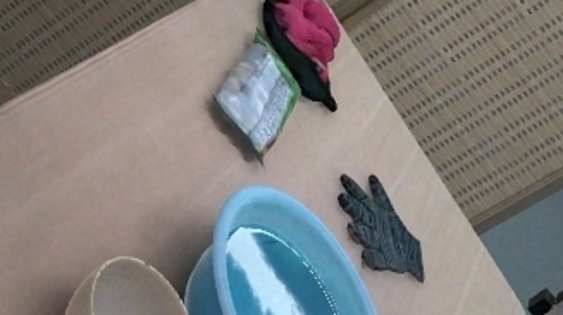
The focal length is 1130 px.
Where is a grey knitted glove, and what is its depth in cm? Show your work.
Position in the image: (405, 253)
Endpoints: (341, 175), (404, 271)
Span in pixels = √((404 - 341)² + (271 - 175)²) = 115 px
Physical span ≈ 14.7 cm
Depth = focal length × physical span / span in pixels = 1130 × 14.7 / 115 = 144.4 cm
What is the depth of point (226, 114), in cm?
125.6
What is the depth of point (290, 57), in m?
1.473
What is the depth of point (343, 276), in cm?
116.2
